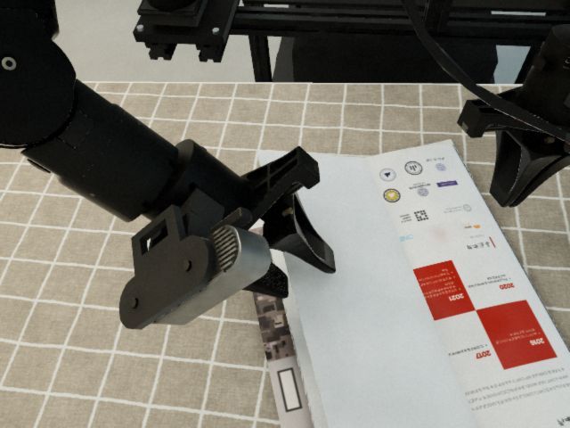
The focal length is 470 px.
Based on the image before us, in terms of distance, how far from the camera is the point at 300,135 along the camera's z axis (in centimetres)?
53.0

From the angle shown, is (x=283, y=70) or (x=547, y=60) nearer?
(x=547, y=60)

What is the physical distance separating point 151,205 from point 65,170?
0.168 feet

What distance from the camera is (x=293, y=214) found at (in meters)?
0.31

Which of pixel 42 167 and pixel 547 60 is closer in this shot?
pixel 42 167

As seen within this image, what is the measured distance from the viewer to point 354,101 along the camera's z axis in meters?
0.55

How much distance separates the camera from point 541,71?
32.1cm

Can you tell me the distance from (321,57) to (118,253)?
24.90 inches

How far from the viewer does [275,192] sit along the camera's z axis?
0.957 ft

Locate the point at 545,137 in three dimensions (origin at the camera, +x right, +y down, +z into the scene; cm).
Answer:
(19.0, -5.6, 34.6)

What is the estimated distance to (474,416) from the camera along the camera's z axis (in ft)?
1.13

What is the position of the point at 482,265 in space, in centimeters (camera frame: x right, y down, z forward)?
(17.1, 4.4, 41.1)

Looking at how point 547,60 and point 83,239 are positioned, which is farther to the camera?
point 83,239

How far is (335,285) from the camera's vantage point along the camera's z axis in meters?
0.37

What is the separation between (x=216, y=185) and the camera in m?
0.29

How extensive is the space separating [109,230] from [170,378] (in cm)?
16.7

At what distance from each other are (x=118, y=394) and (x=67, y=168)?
0.22 meters
